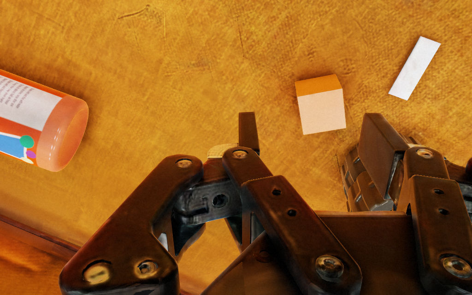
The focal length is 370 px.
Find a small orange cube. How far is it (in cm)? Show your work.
Pixel: (324, 90)
Opposite edges: (317, 77), (325, 131)
Size in pixels = √((325 − 317)² + (131 − 77)²) = 55 px
Actual size ≈ 3.4 cm
Distance = focal length × actual size ÷ size in pixels = 370 × 3.4 ÷ 55 = 22.9 cm
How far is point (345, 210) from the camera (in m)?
0.282
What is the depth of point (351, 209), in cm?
22.0
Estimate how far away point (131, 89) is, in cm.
24.5
